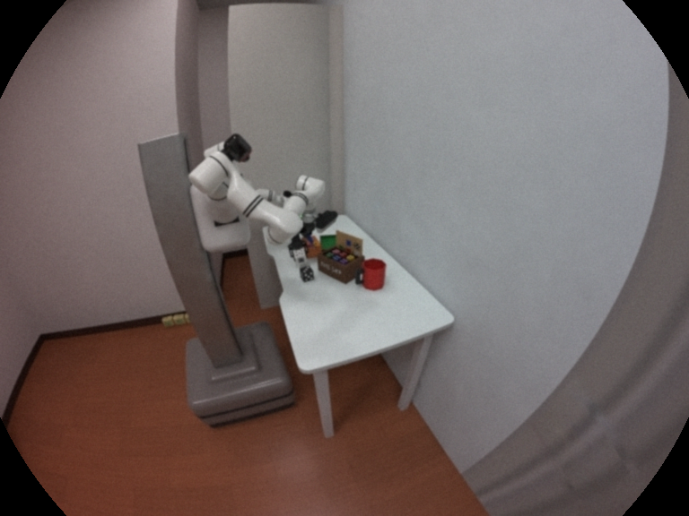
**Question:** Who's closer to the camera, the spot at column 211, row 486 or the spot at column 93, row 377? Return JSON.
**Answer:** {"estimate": "spot at column 211, row 486"}

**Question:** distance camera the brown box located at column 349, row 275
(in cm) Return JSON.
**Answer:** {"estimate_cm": 108.3}

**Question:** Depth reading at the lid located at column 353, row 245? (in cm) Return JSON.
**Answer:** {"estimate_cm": 112.8}

